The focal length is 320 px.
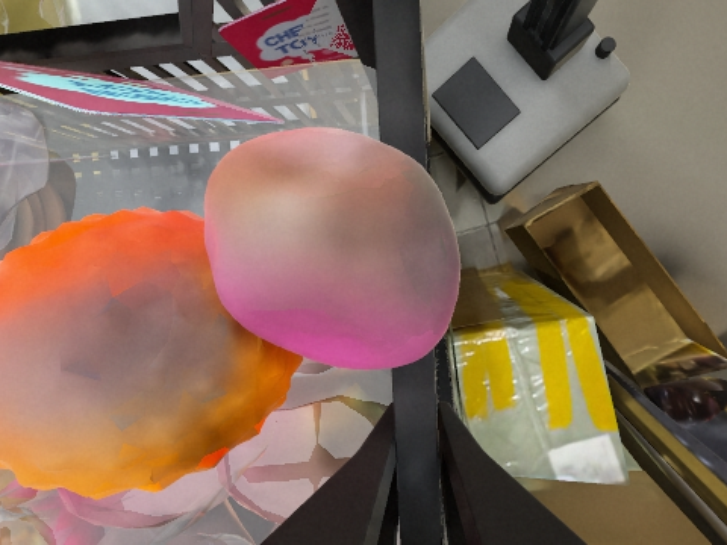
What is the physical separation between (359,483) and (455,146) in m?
0.945

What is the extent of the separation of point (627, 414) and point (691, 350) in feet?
0.930

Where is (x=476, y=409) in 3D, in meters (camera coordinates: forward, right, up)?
(0.612, 0.234, -0.276)

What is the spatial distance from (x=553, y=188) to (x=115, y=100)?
1151mm

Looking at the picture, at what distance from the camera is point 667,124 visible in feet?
2.873

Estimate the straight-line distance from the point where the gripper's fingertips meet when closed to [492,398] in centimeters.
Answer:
58.8

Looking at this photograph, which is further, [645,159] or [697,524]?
[645,159]

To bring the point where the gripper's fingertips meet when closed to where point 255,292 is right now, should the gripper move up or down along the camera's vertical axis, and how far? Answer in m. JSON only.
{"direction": "up", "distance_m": 0.046}

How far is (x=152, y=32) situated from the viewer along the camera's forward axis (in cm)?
13.2

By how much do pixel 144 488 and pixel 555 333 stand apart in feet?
2.120

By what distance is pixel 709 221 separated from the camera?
2.820 ft

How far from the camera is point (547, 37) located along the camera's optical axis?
666 mm

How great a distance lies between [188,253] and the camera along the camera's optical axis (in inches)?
2.64

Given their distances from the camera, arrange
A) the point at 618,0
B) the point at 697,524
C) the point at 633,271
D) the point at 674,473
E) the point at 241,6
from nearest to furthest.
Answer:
the point at 241,6
the point at 697,524
the point at 674,473
the point at 633,271
the point at 618,0

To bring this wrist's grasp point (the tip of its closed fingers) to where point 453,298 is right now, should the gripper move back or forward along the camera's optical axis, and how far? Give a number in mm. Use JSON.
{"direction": "back", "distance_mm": 51}

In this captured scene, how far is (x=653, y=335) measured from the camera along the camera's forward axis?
81.2 cm

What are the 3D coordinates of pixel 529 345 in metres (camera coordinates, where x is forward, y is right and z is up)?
(0.574, 0.327, -0.143)

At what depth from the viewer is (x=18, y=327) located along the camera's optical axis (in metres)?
0.057

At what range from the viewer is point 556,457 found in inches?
23.13

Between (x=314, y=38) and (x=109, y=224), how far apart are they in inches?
3.48

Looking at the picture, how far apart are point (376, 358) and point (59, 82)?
0.117 m

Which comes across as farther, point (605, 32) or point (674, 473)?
point (605, 32)

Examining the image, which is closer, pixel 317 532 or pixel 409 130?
pixel 317 532

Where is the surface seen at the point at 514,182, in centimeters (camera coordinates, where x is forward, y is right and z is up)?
(83.7, 43.1, 25.2)

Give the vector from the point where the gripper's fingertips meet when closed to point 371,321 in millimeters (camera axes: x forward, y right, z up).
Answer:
(-57, -19, 41)

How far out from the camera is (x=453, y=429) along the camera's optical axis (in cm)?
8.1

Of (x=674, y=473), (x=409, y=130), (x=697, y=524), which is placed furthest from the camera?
(x=674, y=473)
